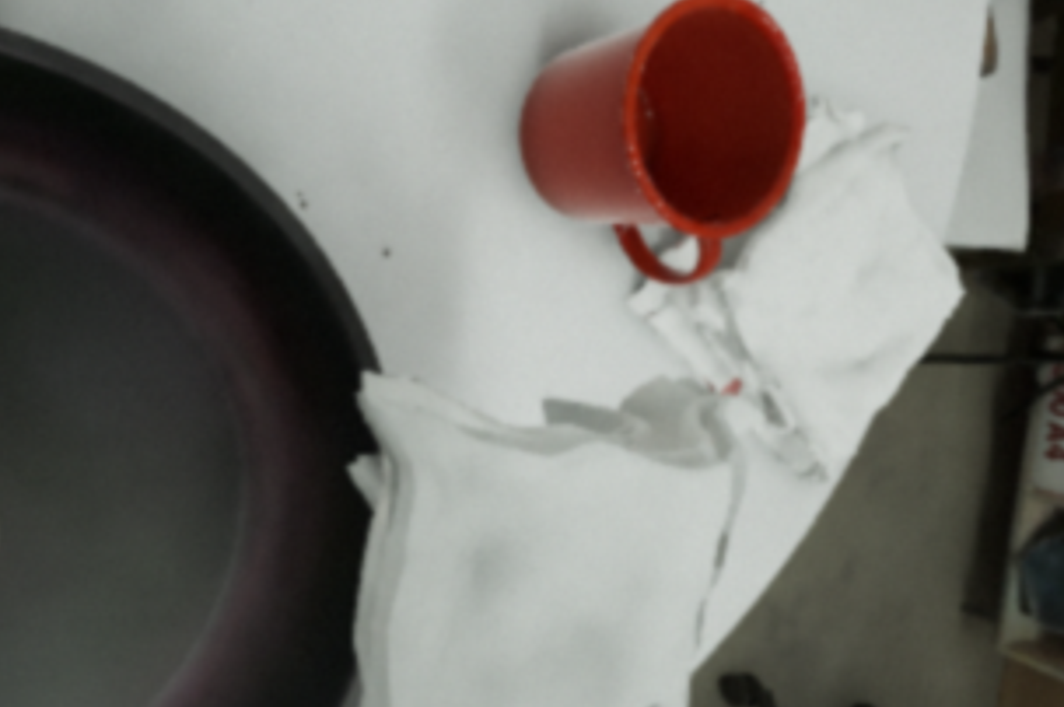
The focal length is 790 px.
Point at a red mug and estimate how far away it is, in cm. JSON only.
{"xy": [621, 134], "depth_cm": 28.9}
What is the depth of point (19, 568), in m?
0.277
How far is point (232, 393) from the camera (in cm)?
30.2
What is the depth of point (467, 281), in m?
0.352
